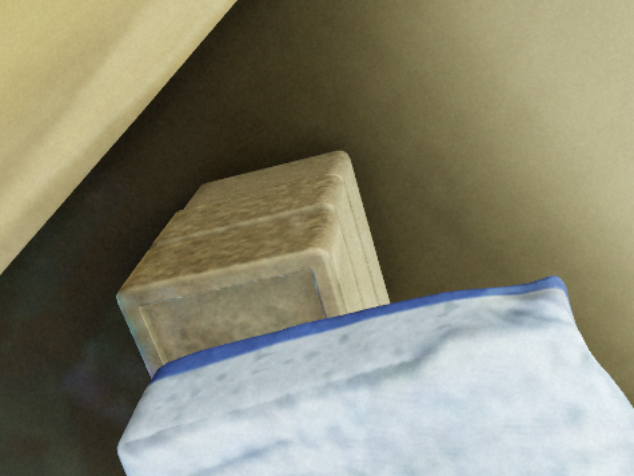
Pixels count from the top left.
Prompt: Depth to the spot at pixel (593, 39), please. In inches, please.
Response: The spot at pixel (593, 39) sits about 9.1 inches away.

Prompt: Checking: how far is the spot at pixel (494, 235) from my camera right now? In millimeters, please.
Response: I'd say 259 millimeters.

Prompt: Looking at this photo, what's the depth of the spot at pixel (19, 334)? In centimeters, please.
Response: Close to 29.5 centimeters.

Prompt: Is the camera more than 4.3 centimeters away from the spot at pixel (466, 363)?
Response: yep

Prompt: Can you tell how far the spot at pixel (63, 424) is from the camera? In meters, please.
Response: 0.310 meters.

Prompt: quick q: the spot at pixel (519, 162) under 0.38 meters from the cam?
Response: yep

